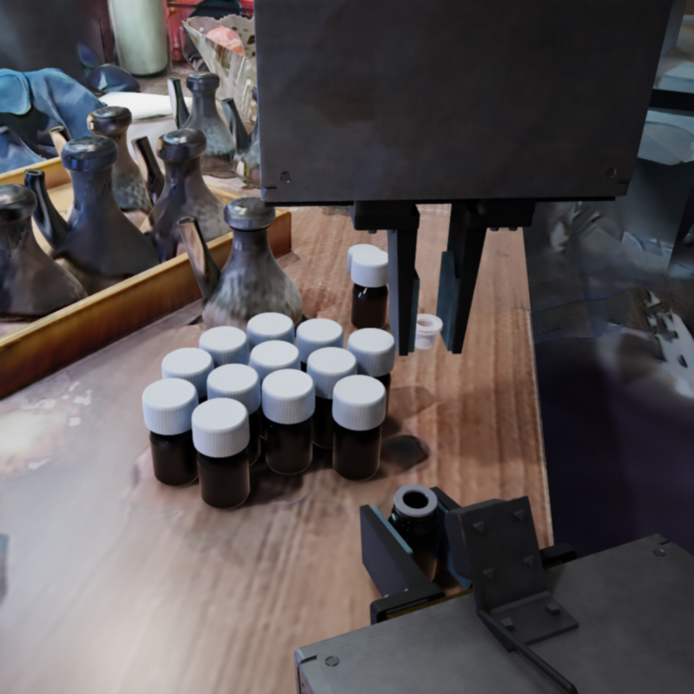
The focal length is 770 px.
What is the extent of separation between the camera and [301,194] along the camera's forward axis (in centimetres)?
30.3

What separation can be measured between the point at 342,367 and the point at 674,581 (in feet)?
0.62

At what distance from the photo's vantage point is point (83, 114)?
82.4 cm

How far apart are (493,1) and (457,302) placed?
0.13 m

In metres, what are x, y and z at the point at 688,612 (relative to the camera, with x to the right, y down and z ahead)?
(0.115, 0.089, 0.257)

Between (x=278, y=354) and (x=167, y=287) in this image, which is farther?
(x=167, y=287)

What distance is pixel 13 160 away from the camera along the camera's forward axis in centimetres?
72.9

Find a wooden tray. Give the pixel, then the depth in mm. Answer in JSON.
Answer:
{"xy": [80, 327], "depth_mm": 484}

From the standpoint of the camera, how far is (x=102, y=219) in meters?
0.53

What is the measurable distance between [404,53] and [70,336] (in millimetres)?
297

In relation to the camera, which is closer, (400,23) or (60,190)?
(400,23)

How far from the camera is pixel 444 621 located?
25.9 centimetres

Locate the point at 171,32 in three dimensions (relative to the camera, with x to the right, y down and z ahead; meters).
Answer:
(-0.263, -0.472, 1.151)

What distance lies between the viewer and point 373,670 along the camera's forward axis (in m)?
0.24

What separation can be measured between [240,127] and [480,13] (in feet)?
1.68

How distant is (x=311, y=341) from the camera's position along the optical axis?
1.387ft

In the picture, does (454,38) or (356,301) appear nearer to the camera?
(454,38)

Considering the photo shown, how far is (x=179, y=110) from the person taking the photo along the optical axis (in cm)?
79.6
